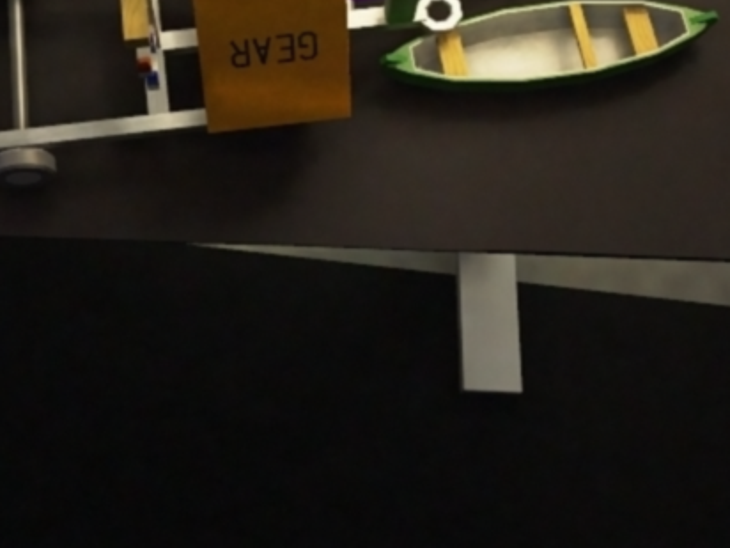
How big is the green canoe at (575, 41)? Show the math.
Real size: about 23.1 cm
Opposite edges: (381, 67), (713, 23)
Apparent size = sqrt((713 - 381)^2 + (67 - 23)^2) = 335 px
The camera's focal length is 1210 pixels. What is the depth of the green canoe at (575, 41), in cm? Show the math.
Distance = focal length * real size / apparent size = 1210 * 23.1 / 335 = 83.4 cm
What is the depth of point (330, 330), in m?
1.533
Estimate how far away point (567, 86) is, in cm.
85.0
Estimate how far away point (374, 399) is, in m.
1.497
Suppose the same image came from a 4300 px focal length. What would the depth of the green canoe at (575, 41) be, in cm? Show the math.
Distance = focal length * real size / apparent size = 4300 * 23.1 / 335 = 296.5 cm
